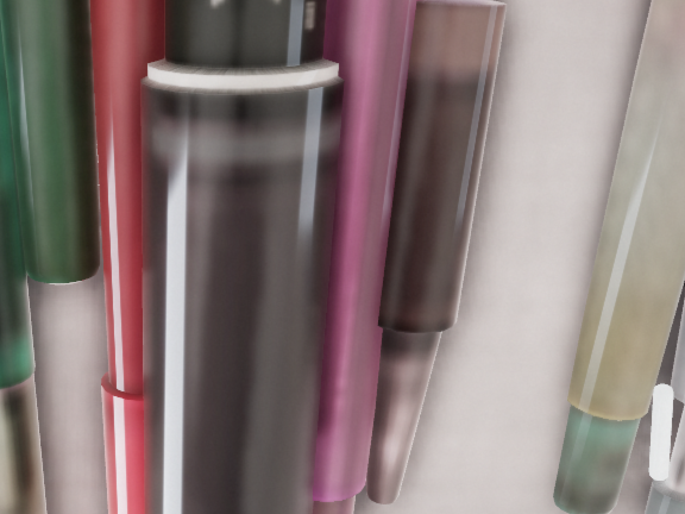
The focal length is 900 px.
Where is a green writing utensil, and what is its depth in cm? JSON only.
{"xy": [6, 494], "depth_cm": 10.0}
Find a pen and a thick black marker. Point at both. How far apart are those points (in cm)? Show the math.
Pen: pixel (466, 80), depth: about 8.3 cm
Thick black marker: pixel (224, 333), depth: about 8.4 cm
Offset in the image plane: about 3.3 cm
Depth offset = 8.4 - 8.3 = 0.1 cm
Distance = sqrt(offset in the image plane^2 + depth offset^2) = sqrt(3.3^2 + 0.1^2) = 3.3 cm
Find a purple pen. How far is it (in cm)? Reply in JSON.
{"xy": [366, 10], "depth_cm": 8.1}
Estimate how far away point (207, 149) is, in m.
0.079
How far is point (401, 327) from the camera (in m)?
0.092
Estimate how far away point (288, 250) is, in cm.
8.3
